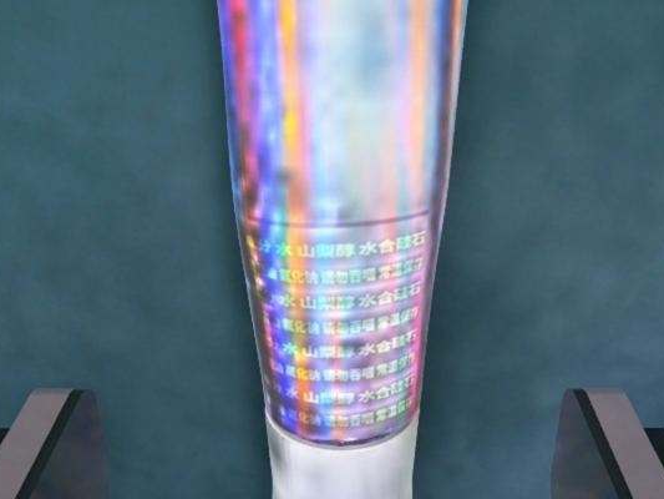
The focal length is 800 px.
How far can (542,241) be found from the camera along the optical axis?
17.4 centimetres

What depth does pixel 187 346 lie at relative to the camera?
0.190 meters

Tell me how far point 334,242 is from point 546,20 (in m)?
0.060

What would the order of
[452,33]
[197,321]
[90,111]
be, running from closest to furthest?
[452,33], [90,111], [197,321]

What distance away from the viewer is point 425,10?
0.134m

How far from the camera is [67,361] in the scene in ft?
0.632

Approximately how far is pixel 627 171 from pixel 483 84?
37 millimetres

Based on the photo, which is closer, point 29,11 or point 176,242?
point 29,11

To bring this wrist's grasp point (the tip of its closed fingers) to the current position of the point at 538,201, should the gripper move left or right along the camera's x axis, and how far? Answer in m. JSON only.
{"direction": "right", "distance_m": 0.045}

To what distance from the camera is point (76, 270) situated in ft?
0.594

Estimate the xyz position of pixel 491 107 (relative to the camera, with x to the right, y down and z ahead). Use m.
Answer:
(0.032, -0.029, 0.161)

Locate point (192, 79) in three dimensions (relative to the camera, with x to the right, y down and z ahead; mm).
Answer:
(-28, -34, 160)

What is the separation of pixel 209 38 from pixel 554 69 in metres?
0.068

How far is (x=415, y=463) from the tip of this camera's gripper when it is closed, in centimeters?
10.0

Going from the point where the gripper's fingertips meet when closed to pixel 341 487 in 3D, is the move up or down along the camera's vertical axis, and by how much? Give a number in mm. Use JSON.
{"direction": "down", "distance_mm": 22}

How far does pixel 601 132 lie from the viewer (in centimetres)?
16.2

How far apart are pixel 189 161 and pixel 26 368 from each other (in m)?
0.069

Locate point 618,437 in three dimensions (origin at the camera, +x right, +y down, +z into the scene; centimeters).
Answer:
(3.4, 2.3, 9.5)

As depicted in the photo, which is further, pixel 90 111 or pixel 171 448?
pixel 171 448

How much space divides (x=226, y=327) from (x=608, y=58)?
102mm

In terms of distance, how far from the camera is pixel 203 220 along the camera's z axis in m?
0.174

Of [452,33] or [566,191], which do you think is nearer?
[452,33]

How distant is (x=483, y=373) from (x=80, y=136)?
0.106 meters

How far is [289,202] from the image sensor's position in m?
0.142

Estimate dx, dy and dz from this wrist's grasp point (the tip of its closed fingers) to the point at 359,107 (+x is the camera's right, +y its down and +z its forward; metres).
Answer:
(0.005, -0.051, 0.025)

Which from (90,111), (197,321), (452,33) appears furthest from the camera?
(197,321)

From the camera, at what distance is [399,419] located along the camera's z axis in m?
0.164
